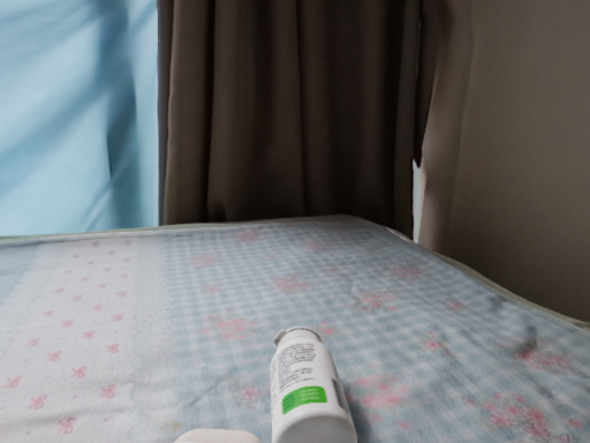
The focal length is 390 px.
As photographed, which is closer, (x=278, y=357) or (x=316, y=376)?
(x=316, y=376)

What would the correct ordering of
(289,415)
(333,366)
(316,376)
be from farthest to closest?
(333,366) > (316,376) > (289,415)

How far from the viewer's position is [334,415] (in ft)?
0.707

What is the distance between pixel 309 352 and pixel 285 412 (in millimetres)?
52

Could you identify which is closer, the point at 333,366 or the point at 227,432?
the point at 227,432

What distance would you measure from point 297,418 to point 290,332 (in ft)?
0.308

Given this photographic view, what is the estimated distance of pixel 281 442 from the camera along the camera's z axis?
215 mm

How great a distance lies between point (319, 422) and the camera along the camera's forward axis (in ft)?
0.702

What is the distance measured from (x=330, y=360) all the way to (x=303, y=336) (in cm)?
3.3

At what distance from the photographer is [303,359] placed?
0.261 m

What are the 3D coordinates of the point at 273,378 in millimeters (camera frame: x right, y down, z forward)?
(-14, 106, 263)

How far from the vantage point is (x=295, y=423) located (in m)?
0.213

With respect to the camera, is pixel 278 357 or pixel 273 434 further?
pixel 278 357

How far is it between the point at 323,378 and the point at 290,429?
0.039m

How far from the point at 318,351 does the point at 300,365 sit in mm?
22

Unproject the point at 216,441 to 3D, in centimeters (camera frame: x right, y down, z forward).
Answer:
(-4.6, 12.8, 22.7)

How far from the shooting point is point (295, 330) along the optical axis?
1.013 feet

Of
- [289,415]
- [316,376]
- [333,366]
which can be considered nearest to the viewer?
[289,415]

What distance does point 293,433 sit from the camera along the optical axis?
214mm

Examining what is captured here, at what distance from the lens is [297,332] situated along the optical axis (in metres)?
0.303

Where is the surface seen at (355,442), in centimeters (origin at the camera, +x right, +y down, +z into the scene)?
(3.4, 12.5, 22.0)

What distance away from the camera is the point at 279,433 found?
21.5 centimetres
